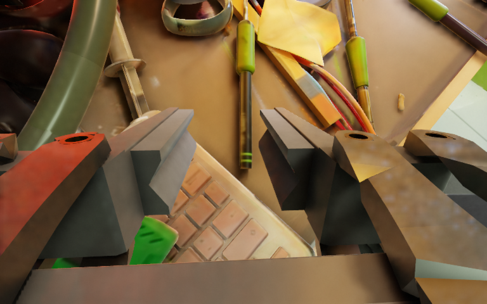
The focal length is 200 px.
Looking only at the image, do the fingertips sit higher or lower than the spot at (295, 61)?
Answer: The fingertips are lower in the image.
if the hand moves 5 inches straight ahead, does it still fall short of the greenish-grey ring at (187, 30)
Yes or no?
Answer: No.
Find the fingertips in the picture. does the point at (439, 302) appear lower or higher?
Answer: In the picture, the point at (439, 302) appears lower than the fingertips.
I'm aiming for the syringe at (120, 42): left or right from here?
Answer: Left.
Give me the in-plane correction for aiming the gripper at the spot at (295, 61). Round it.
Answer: Right: 2 inches, up: 1 inch.
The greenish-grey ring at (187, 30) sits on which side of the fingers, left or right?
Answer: Left.
